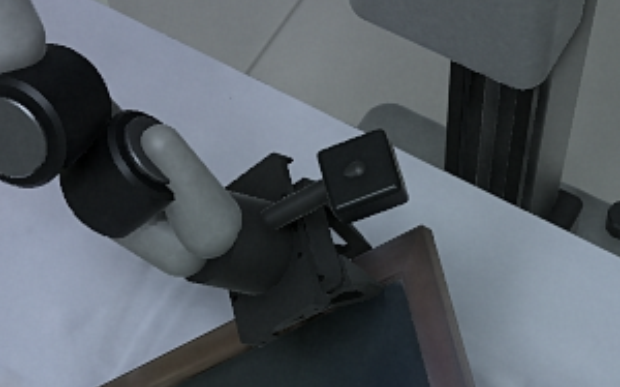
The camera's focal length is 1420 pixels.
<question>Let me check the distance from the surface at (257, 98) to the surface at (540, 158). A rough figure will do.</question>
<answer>That's roughly 36 cm.</answer>
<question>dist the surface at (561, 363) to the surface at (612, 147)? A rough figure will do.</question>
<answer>I'd say 98 cm.</answer>
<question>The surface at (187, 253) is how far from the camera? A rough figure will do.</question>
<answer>Approximately 80 cm.</answer>
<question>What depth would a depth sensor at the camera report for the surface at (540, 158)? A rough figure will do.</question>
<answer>Roughly 140 cm from the viewpoint.</answer>
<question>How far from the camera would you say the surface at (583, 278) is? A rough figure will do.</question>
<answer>108 cm from the camera.</answer>
